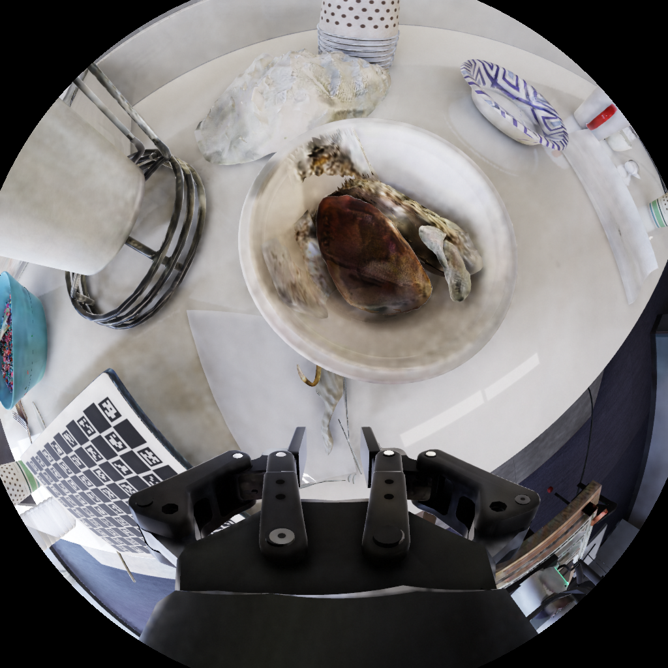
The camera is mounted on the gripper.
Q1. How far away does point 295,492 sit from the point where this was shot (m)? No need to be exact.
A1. 0.07 meters

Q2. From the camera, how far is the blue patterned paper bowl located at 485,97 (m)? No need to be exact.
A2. 0.13 meters

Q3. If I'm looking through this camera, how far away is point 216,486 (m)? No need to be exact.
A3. 0.09 meters

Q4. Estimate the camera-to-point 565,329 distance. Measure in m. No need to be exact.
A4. 0.17 meters

